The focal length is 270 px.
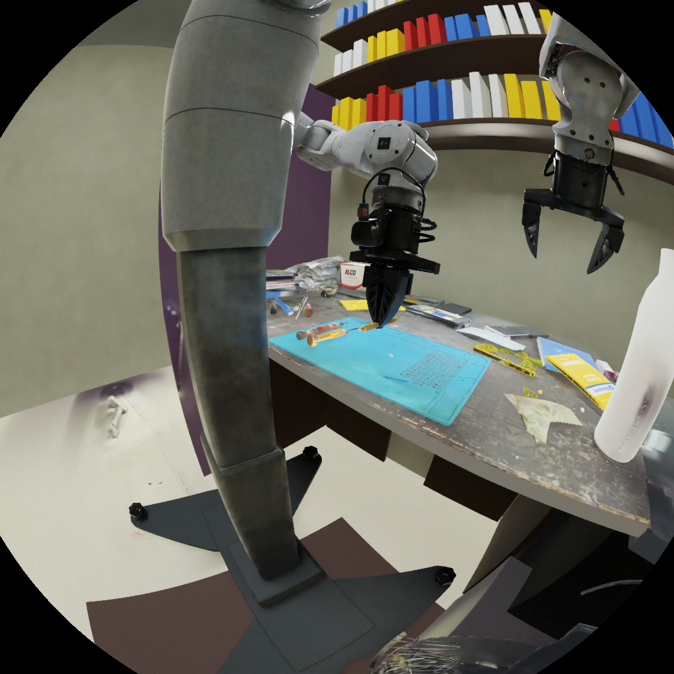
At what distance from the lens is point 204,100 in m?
0.157

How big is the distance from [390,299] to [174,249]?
0.288 metres

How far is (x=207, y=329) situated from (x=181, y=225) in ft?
0.379

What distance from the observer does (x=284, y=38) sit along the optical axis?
149mm

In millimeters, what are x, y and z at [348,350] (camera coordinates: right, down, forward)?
(18, 21, 429)

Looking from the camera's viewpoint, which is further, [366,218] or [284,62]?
[366,218]

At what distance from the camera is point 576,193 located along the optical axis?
193mm

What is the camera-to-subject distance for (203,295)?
259 mm

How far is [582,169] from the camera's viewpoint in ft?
0.546

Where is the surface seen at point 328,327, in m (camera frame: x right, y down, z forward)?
(-0.017, -0.018, 0.501)

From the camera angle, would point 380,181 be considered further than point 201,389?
Yes

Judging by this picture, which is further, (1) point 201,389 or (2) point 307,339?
(2) point 307,339

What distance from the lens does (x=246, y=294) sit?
0.289 meters

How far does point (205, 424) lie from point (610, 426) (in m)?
0.492

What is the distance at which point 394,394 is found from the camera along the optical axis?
1.017ft

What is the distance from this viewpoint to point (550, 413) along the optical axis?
25.0 cm

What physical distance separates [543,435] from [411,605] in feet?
2.336
